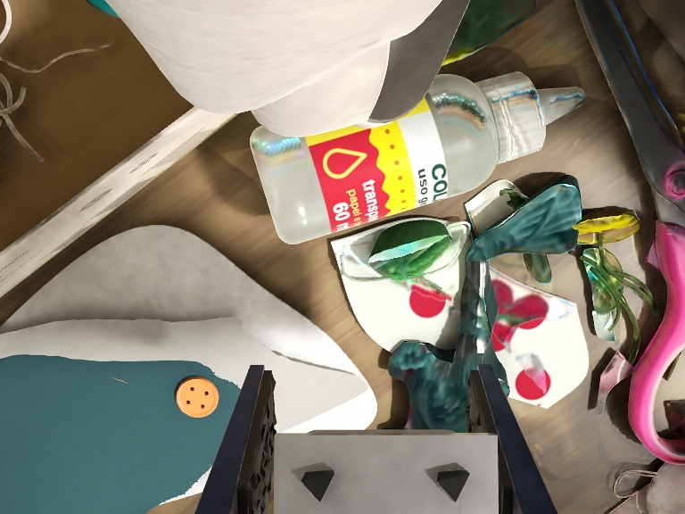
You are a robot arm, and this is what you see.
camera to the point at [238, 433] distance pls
~7.0 inches
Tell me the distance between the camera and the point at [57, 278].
~10.7 inches
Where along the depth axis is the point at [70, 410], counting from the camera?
~10.7 inches
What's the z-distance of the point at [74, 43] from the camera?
~10.1 inches
